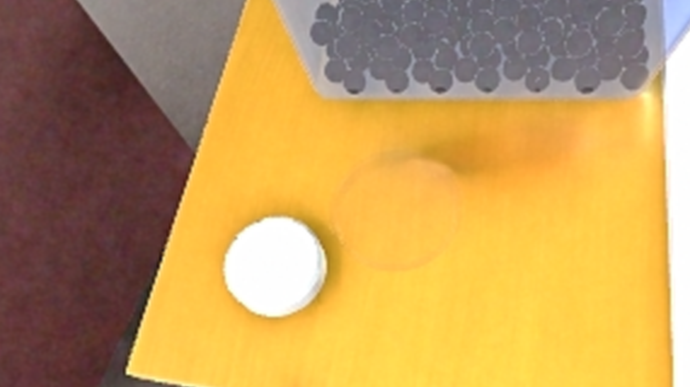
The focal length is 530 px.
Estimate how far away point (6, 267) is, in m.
0.501
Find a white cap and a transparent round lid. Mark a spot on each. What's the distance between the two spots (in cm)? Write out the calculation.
White cap: at (265, 264), depth ≈ 27.0 cm
Transparent round lid: at (412, 211), depth ≈ 28.3 cm
Difference across the image ≈ 8.2 cm
Depth difference = 28.3 − 27.0 = 1.3 cm
Straight-line distance = √(difference across the image² + depth difference²) = √(8.2² + 1.3²) = 8.3 cm
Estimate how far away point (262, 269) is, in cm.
27.0
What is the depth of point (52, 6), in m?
0.479
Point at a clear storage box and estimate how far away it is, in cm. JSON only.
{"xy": [441, 1], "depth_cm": 23.1}
